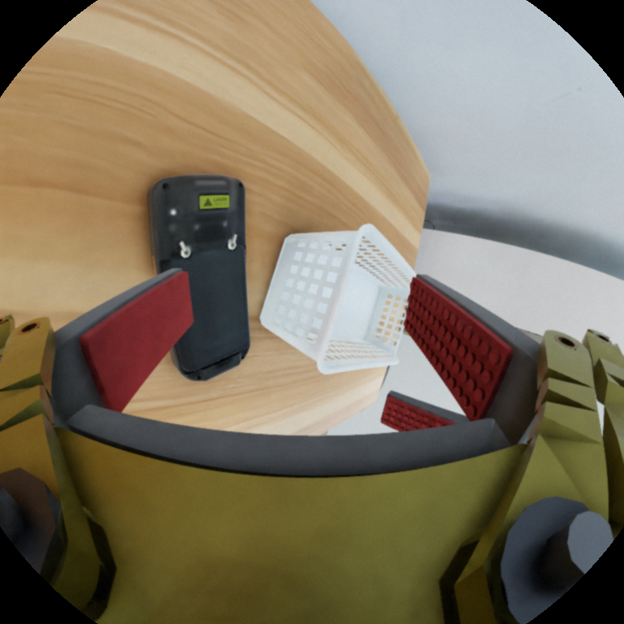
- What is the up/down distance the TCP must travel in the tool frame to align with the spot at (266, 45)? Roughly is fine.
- up by 0.20m
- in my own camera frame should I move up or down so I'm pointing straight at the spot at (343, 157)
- up
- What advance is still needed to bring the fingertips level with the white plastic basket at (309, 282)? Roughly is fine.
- 0.10m
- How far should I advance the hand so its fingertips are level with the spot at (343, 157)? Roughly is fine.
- 0.23m
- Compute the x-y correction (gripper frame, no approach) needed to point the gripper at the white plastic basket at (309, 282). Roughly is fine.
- right by 0.01m, down by 0.03m
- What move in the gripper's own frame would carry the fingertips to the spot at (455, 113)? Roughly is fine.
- right by 0.25m, up by 0.23m, forward by 0.29m
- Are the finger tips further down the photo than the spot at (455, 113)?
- yes
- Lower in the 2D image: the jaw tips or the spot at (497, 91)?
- the jaw tips
